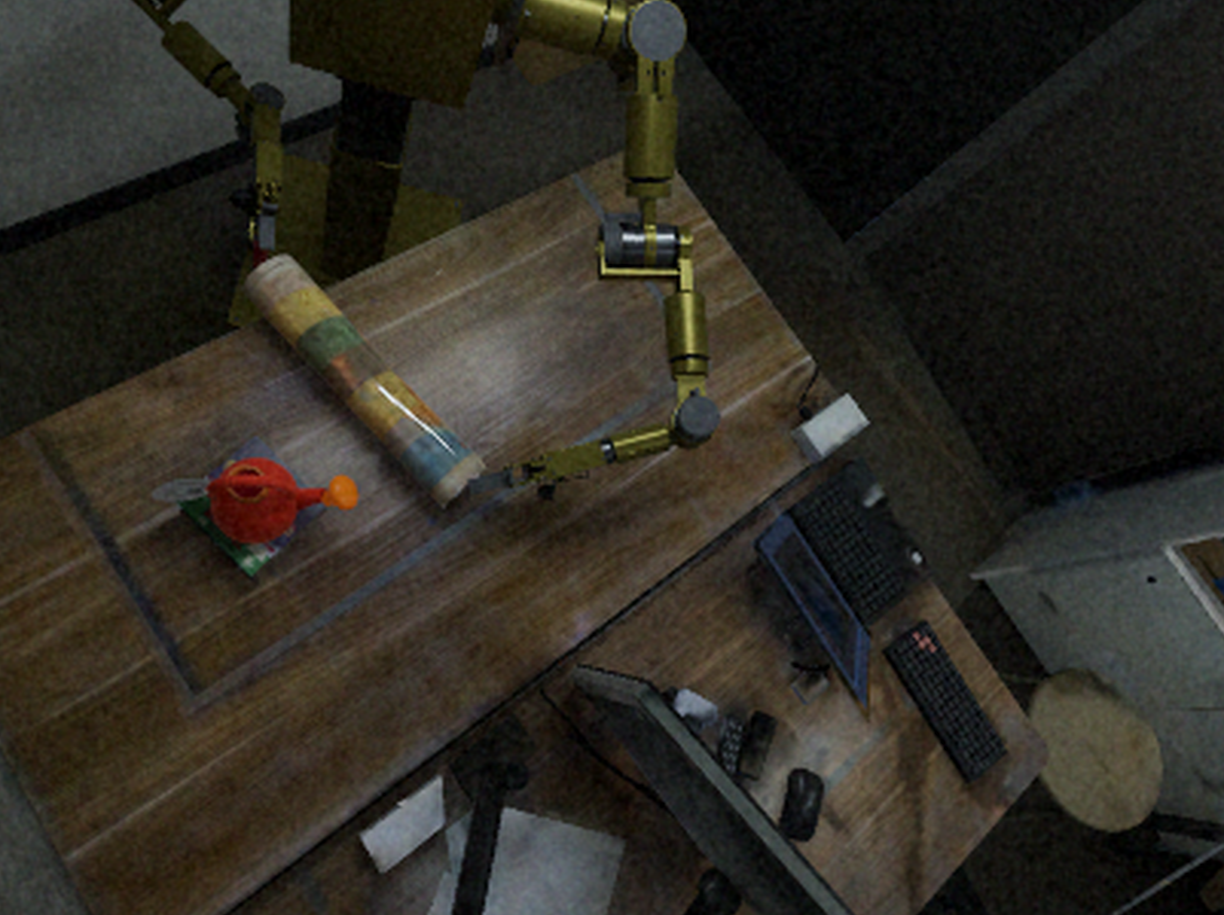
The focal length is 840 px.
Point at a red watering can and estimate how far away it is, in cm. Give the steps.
Pixel: (245, 492)
Endpoints: (155, 500), (356, 500)
Span in the image = 356 - 155 = 201 px
True span ~ 27.1 cm
Depth = focal length * true span / span in the image = 840 * 27.1 / 201 = 113.3 cm
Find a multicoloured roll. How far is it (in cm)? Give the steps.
Pixel: (392, 401)
Endpoints: (259, 267), (465, 487)
Span in the image = sqrt((465 - 259)**2 + (487 - 267)**2) = 301 px
True span ~ 47.8 cm
Depth = focal length * true span / span in the image = 840 * 47.8 / 301 = 133.4 cm
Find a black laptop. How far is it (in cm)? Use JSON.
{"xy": [850, 529], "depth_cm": 163.4}
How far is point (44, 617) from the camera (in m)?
1.180
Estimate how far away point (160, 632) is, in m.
1.214
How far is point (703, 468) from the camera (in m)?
1.548
